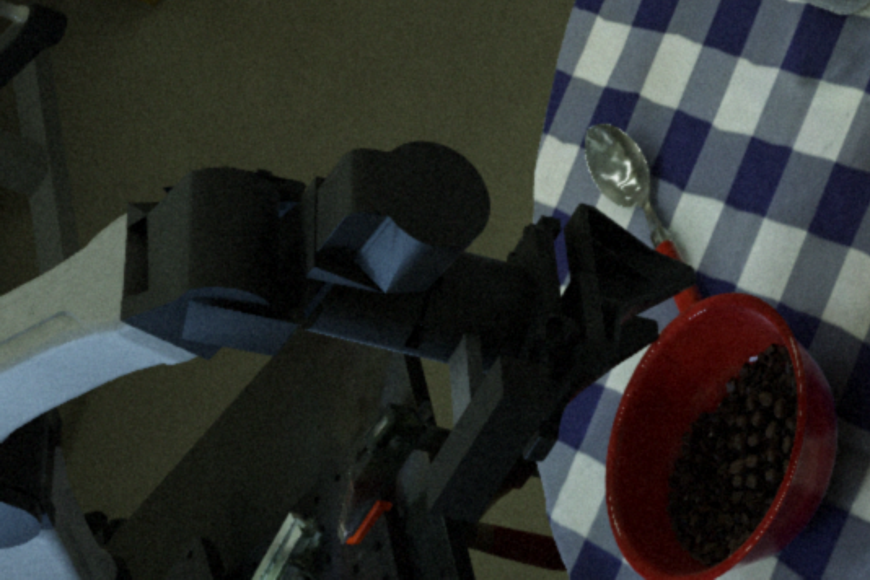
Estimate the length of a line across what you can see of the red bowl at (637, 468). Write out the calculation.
Physical size ≈ 16.0 cm
Opposite edges: (720, 293), (720, 575)
Size in the image = 575 - 293 = 282 px
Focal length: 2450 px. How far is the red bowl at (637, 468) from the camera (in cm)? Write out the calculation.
Depth = focal length · physical size / size in the image = 2450 · 16.0 / 282 = 139.0 cm
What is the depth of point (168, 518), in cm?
182.2
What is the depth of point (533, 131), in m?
3.029
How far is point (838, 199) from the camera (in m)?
1.394
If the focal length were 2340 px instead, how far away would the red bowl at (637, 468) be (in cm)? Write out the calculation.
Depth = focal length · physical size / size in the image = 2340 · 16.0 / 282 = 132.8 cm
